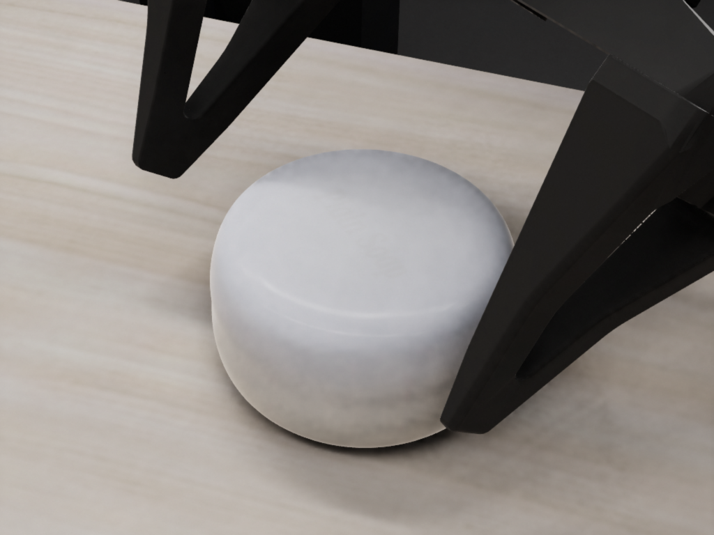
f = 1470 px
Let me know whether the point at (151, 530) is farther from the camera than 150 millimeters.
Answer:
yep
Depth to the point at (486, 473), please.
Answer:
307 millimeters from the camera.
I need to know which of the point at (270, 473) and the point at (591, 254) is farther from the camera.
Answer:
Farther: the point at (270, 473)
